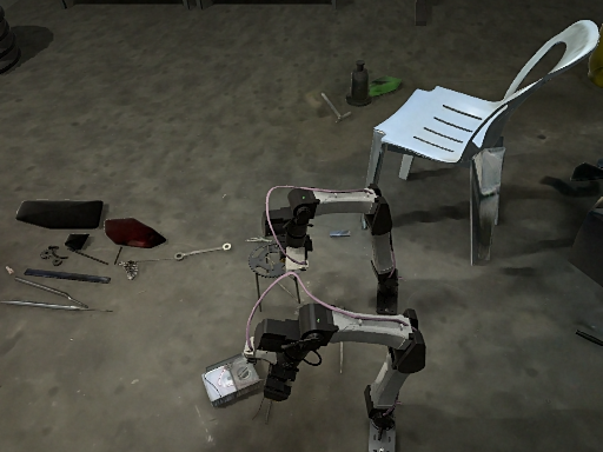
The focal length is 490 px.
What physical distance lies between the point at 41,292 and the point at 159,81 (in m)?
1.55

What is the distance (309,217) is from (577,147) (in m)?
1.57

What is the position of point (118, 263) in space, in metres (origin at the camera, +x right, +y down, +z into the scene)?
(-0.701, 0.142, 1.878)

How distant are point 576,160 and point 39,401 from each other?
2.27m

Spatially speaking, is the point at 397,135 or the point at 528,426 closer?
the point at 528,426

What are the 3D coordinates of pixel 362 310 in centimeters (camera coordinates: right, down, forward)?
(20.5, 28.5, 166.2)

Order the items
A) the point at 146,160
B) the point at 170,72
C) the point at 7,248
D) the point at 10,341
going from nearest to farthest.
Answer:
the point at 10,341, the point at 7,248, the point at 146,160, the point at 170,72

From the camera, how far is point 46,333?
5.463 feet

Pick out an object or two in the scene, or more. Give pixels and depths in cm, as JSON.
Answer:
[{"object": "green scoop", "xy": [391, 85], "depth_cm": 266.0}, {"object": "white plastic chair", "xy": [486, 179], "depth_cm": 158.5}, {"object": "pointed steel rod", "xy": [47, 306], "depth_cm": 172.9}, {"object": "dark red slab", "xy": [123, 231], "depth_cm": 194.0}, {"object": "sprocket stand", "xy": [259, 264], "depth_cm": 156.6}, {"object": "black panel", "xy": [39, 210], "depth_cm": 205.9}]

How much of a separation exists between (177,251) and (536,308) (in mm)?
1303

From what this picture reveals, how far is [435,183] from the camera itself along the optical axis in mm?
2108

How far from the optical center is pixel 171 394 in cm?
148.2

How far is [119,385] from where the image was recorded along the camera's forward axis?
151.4 centimetres

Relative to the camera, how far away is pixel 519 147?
7.383 ft

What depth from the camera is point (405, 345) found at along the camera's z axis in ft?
3.48

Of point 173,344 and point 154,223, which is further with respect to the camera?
point 154,223

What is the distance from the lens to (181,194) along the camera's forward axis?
2.15 m

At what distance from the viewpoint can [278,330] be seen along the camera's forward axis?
1.02m
